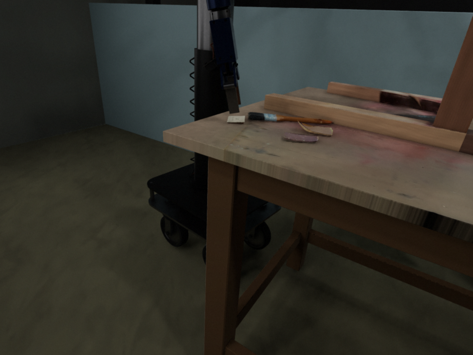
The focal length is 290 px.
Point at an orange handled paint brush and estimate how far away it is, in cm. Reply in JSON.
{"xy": [277, 118], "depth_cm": 70.8}
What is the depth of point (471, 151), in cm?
58.3
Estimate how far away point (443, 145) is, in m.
0.609
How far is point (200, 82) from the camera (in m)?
1.167
